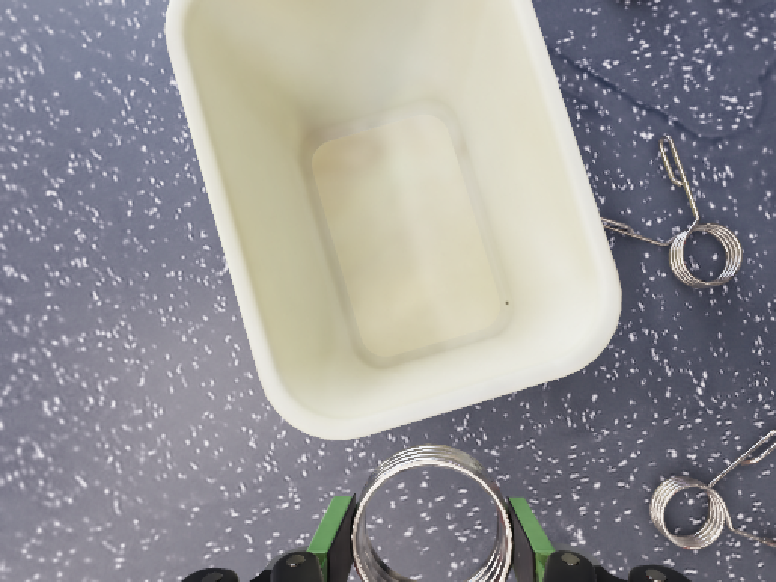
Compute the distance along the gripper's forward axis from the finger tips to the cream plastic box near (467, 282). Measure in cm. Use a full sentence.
Along where the gripper points, the separation between its tips and the cream plastic box near (467, 282) is 19.8 cm.
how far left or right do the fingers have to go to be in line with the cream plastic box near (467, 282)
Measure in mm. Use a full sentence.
The arm's lateral step to align the jaws with the cream plastic box near (467, 282) is 37 mm to the right.
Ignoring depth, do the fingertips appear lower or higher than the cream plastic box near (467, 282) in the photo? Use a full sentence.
The fingertips are lower in the photo.
